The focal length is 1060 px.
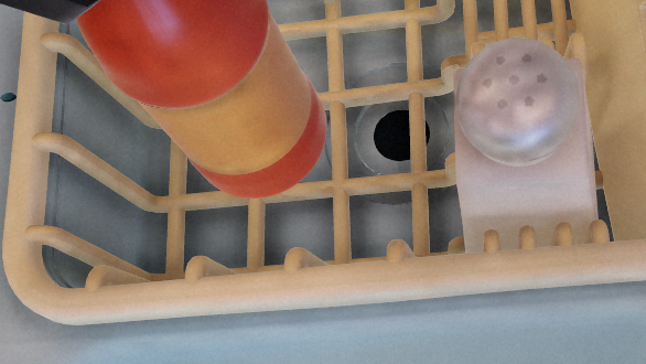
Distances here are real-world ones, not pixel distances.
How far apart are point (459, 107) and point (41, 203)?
0.121 m

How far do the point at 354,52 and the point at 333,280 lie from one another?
112 millimetres

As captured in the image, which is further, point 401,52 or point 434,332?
point 401,52

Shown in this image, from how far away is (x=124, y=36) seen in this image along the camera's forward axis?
0.183m

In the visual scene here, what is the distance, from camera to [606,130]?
0.918 ft

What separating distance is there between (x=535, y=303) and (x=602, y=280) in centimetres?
1.7

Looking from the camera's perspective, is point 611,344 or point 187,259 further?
point 187,259

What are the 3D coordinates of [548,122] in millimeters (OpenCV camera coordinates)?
(46, -12, 214)

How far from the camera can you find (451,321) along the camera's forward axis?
25.1cm

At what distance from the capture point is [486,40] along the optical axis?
30.6 cm

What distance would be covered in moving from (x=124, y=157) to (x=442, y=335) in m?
0.127

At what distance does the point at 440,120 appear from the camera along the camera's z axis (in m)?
0.328

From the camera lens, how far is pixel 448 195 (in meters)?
0.317

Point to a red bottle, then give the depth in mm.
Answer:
(171, 31), 182 mm

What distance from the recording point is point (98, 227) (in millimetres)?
311

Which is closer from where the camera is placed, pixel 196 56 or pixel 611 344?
pixel 196 56

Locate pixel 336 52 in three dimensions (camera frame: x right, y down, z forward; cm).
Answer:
(0.4, -4.0, 33.3)

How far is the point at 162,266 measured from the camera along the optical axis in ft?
1.088
